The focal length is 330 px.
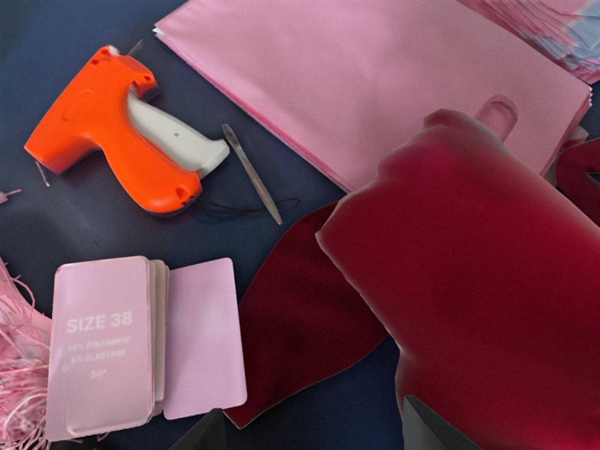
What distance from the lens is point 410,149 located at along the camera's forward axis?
16.1 centimetres

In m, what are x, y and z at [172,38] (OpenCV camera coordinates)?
(-0.099, -0.146, 0.256)

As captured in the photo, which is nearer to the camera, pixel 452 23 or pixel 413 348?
pixel 413 348

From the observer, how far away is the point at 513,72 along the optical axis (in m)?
0.280

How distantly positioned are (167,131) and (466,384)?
226 mm

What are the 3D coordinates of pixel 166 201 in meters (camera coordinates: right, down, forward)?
(-0.085, -0.015, 0.210)

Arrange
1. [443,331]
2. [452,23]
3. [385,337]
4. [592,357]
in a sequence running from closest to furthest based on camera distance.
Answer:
[592,357] → [443,331] → [385,337] → [452,23]

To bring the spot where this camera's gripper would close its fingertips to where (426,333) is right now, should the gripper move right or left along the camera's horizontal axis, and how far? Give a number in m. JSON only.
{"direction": "right", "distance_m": 0.047}

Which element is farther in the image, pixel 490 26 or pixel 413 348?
pixel 490 26

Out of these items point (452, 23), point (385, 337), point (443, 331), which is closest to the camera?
point (443, 331)

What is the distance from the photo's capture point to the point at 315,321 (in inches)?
8.01

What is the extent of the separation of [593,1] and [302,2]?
271 millimetres

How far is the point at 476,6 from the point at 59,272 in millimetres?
402

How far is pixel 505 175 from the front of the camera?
12.6cm

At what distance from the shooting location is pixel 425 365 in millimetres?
140

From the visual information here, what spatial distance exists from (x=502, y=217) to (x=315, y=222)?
12.1cm

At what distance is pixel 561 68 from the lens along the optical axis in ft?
0.941

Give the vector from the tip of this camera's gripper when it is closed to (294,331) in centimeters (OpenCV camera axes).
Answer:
(-0.7, 0.5, 9.6)

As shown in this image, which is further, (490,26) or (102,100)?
(490,26)

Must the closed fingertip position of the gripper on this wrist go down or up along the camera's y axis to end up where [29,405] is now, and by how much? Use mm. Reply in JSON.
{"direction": "down", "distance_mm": 38}

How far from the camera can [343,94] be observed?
256 mm

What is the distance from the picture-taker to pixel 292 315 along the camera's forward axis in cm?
20.2

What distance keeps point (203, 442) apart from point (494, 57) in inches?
13.45

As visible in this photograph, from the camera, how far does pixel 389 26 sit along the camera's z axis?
0.922 feet

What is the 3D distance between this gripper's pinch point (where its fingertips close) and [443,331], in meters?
0.059

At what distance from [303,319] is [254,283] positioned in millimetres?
38

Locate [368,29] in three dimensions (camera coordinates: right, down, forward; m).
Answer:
(0.058, -0.166, 0.278)
